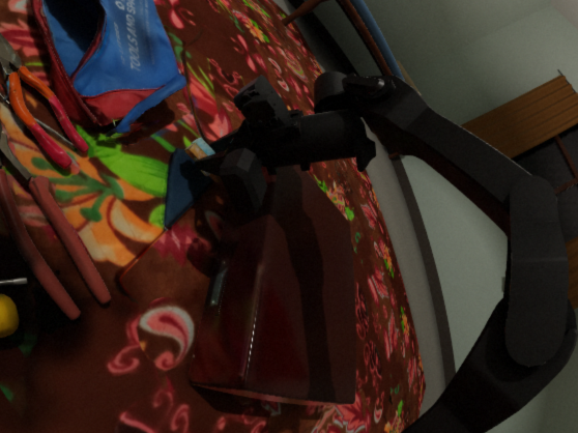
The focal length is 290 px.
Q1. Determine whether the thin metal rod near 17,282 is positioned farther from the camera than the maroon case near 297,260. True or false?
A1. false

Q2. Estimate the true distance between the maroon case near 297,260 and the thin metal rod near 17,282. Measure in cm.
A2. 33

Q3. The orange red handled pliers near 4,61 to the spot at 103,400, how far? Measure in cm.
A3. 37

